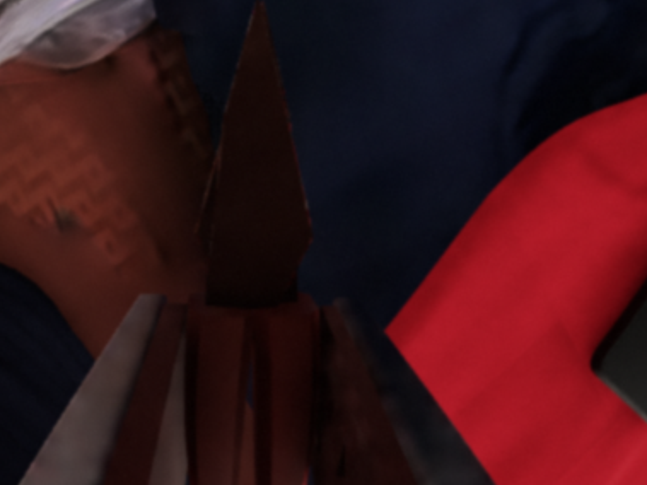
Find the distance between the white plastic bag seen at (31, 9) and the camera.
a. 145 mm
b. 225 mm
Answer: b. 225 mm
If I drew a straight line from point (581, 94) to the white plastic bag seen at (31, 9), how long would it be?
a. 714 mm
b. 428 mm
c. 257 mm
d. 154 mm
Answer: c. 257 mm
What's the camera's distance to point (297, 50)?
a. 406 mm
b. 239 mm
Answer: b. 239 mm
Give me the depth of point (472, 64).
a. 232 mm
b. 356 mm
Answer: a. 232 mm
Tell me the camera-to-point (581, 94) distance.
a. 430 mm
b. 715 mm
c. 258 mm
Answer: c. 258 mm
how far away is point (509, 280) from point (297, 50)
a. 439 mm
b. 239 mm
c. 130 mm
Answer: c. 130 mm
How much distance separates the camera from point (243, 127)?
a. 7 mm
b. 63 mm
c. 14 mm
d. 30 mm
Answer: b. 63 mm
